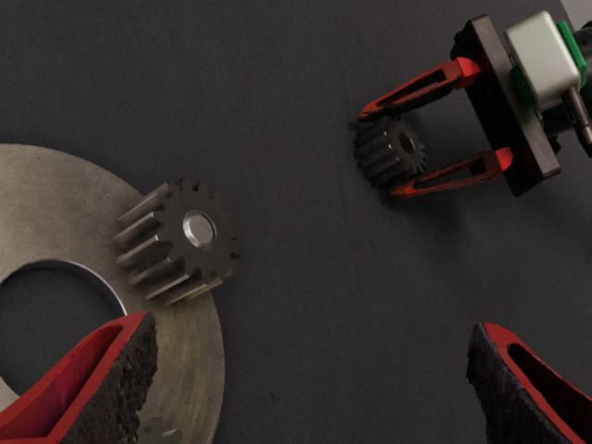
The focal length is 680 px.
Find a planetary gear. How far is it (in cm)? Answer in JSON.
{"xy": [174, 255], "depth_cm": 23.5}
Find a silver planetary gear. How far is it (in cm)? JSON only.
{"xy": [403, 154], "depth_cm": 40.6}
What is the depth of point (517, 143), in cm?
40.1
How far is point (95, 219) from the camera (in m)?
0.249
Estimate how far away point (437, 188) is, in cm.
40.7
